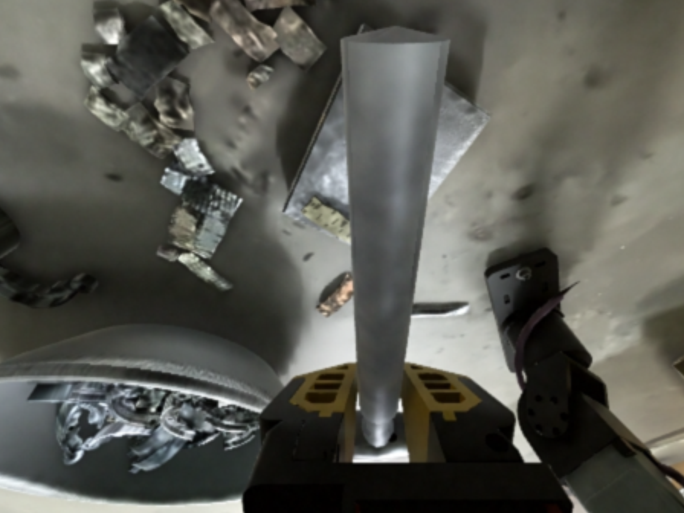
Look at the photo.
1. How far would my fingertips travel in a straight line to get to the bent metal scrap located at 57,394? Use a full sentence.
From the end effector fingertips to the bent metal scrap located at 57,394 it is 37.2cm.
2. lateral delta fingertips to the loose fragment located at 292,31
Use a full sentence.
The lateral move that lines the hand up with the loose fragment located at 292,31 is 5.1cm to the left.
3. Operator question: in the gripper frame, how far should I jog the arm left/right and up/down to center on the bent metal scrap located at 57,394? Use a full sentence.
Aligning the claw with the bent metal scrap located at 57,394 in gripper coordinates takes 32.6cm to the left and 12.3cm down.
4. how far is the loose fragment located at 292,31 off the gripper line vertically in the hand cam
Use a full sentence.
On the wrist cam picture, the loose fragment located at 292,31 is away from where the fingers aim, vertically, by 18.3cm up.
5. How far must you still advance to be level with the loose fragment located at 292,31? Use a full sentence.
The approach-axis offset between the TCP and the loose fragment located at 292,31 is 7.3cm.
